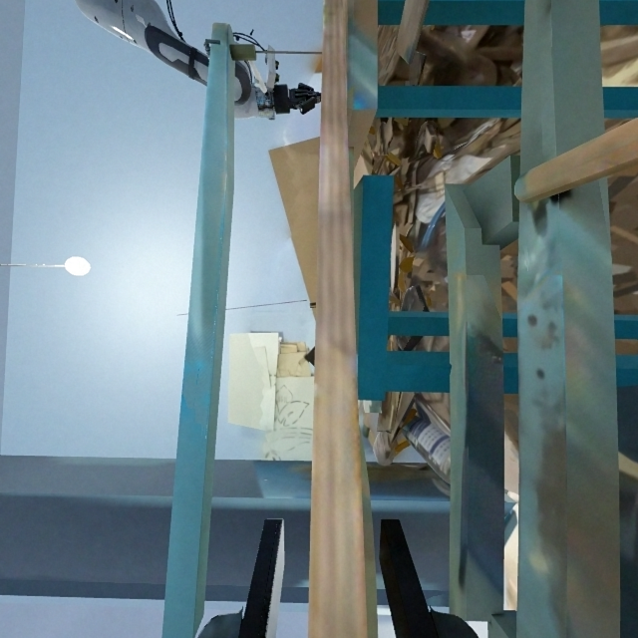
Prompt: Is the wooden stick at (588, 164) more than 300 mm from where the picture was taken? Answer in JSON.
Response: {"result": false}

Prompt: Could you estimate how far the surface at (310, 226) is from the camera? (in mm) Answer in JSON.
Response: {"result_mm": 1644}

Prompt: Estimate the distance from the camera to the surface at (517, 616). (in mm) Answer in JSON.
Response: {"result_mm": 236}

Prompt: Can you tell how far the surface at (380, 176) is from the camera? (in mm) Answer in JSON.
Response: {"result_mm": 294}

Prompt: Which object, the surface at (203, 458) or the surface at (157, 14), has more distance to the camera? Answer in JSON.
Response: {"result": "surface at (157, 14)"}

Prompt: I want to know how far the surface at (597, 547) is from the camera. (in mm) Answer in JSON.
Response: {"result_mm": 196}

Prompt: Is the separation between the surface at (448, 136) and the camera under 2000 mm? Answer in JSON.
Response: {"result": true}

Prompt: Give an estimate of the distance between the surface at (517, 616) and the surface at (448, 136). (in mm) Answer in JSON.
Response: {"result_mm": 1550}

